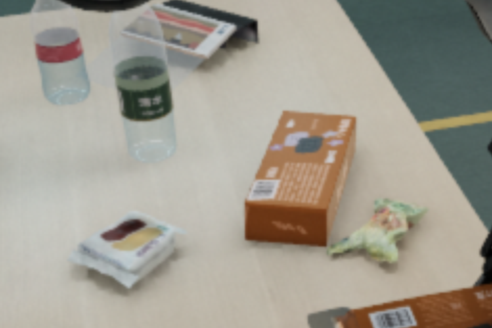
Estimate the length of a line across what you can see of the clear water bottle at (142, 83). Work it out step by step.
True span ≈ 6.3 cm
Edge pixels: (116, 87), (169, 79)
Span in the image = √((169 - 116)² + (87 - 79)²) = 54 px
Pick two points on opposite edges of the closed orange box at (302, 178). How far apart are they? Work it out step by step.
True span ≈ 10.0 cm
Edge pixels: (259, 166), (343, 190)
Span in the image = √((343 - 259)² + (190 - 166)²) = 87 px
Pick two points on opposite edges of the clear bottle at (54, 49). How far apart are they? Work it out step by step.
True span ≈ 6.0 cm
Edge pixels: (35, 53), (81, 44)
Span in the image = √((81 - 35)² + (53 - 44)²) = 47 px
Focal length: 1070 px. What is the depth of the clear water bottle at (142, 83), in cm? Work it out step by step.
Distance = focal length · true span / span in the image = 1070 · 6.3 / 54 = 124.8 cm
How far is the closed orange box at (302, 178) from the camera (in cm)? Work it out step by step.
Distance = focal length · true span / span in the image = 1070 · 10.0 / 87 = 123.0 cm
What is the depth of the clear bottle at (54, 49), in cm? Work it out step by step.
Distance = focal length · true span / span in the image = 1070 · 6.0 / 47 = 136.6 cm
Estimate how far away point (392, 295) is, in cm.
112.1
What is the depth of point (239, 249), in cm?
118.7
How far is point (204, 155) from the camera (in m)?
1.35
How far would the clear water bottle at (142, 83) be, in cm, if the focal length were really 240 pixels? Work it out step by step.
Distance = focal length · true span / span in the image = 240 · 6.3 / 54 = 28.0 cm
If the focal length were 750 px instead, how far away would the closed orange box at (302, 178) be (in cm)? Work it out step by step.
Distance = focal length · true span / span in the image = 750 · 10.0 / 87 = 86.2 cm
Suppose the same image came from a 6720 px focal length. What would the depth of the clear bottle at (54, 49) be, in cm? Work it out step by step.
Distance = focal length · true span / span in the image = 6720 · 6.0 / 47 = 857.9 cm
